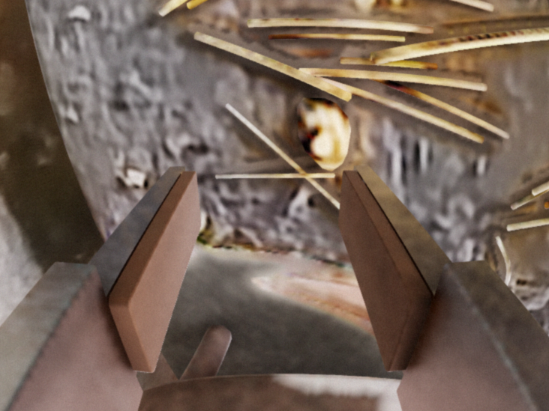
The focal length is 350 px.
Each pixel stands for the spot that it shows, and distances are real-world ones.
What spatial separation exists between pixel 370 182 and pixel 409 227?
0.020 metres

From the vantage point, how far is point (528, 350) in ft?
0.078

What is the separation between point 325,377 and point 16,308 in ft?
0.416

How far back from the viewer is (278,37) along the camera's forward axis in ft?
0.469

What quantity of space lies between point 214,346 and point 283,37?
0.177 metres

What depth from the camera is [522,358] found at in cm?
2.3

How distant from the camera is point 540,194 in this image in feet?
0.481

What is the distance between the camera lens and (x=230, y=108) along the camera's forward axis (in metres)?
0.161

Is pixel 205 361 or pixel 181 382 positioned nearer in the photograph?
pixel 181 382

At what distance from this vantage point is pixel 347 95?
0.140m

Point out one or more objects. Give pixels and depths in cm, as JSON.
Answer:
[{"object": "thin wooden sticks", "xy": [454, 128], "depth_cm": 14.5}]

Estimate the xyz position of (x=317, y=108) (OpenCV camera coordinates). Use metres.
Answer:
(0.019, -0.042, 0.146)

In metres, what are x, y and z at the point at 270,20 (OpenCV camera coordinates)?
(-0.001, -0.082, 0.139)

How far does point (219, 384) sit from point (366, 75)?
148 mm

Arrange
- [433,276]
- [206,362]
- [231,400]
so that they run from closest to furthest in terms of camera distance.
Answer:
[433,276]
[231,400]
[206,362]

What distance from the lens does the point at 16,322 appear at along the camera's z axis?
0.026 meters

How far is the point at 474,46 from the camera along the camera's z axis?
0.411 ft

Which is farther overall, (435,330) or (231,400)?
(231,400)
